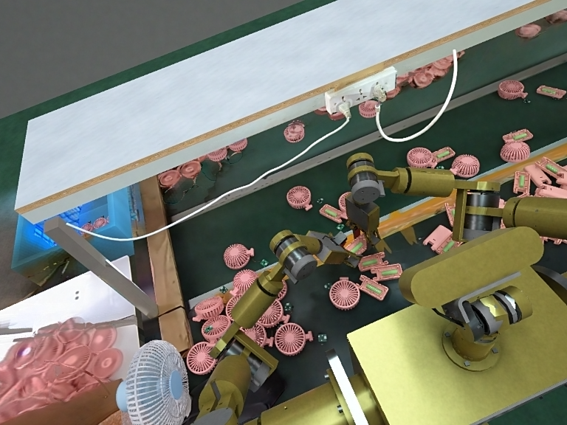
Q: Along the viewing direction, how far away is the white table fan located at x=145, y=393 in metres?
A: Around 0.777 m
Q: Estimate the camera's range to the white cord located at x=378, y=122. Use metres.
A: Around 0.902 m
Q: In the actual world, the pink handle located at x=540, y=177 is how far from pixel x=503, y=88 in metres?
A: Around 0.473 m
Q: Guess how far pixel x=277, y=223 is from the lens. Use metres.
A: Around 1.385 m
